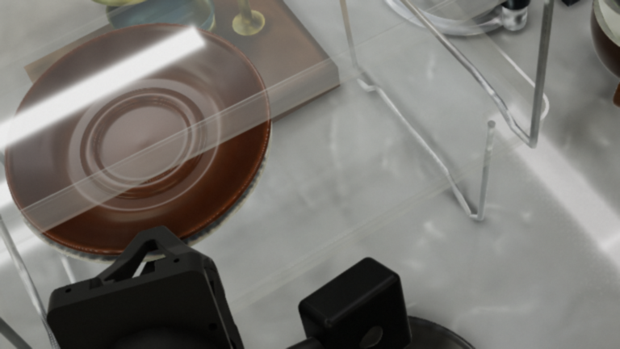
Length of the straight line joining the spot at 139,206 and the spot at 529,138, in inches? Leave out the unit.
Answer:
8.7
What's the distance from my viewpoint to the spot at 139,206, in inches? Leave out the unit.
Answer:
18.0
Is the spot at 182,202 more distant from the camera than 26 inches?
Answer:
no
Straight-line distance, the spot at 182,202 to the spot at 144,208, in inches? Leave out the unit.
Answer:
0.9
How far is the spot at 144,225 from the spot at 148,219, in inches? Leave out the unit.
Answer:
0.2
